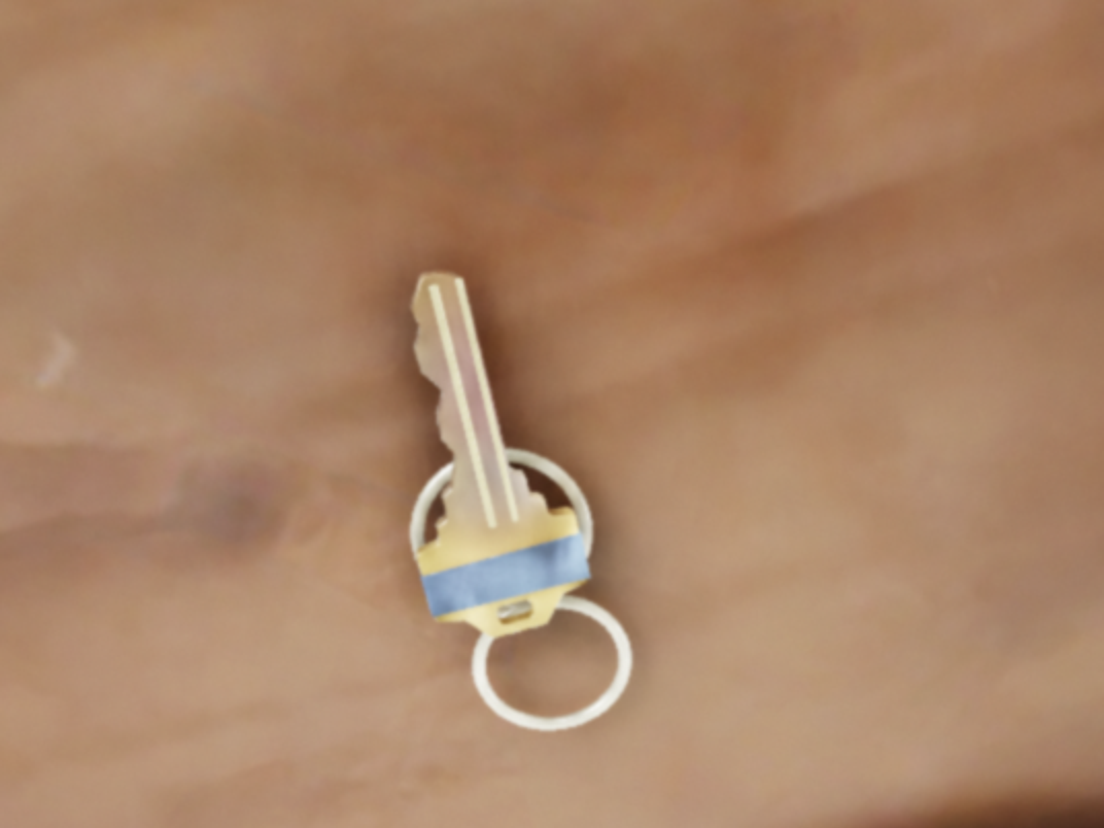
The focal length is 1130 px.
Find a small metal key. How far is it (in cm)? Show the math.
Pixel: (489, 561)
Edges: (409, 526), (571, 477)
Apparent span = √((571 − 409)² + (526 − 477)²) = 169 px
Real span ≈ 2.3 cm
Depth = focal length × real span ÷ apparent span = 1130 × 2.3 ÷ 169 = 15.4 cm
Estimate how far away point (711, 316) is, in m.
0.145
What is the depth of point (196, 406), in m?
0.152
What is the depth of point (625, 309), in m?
0.145
